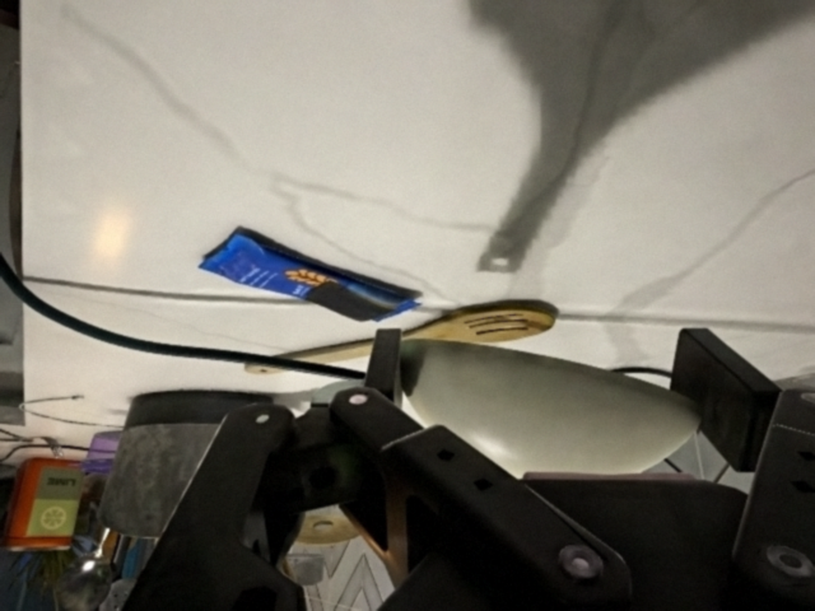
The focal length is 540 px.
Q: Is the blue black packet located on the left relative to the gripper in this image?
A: yes
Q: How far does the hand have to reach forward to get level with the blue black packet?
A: 160 mm
